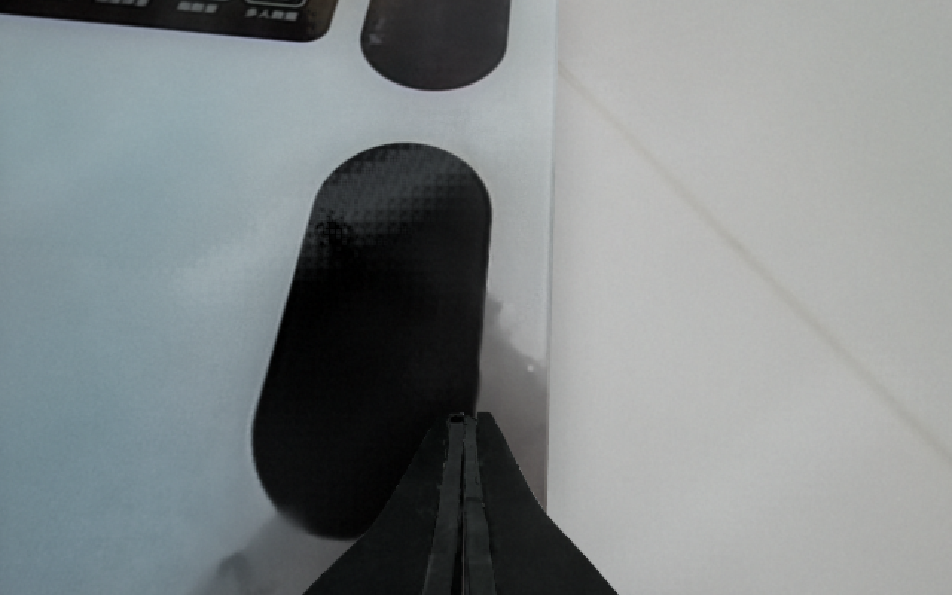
1. How much left-right adjustment before the fingers are lined up with point <36, 402>, in cm? Return JSON. Use signs: + is right.
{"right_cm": -9.1}
2. How much left-right adjustment before the fingers are lined up with point <26, 234>, in cm? Return JSON. Positive means right.
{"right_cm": -10.8}
3. How much left-right adjustment before the fingers are lined up with point <243, 162>, in cm? Return JSON. Use signs: + is right.
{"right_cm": -6.0}
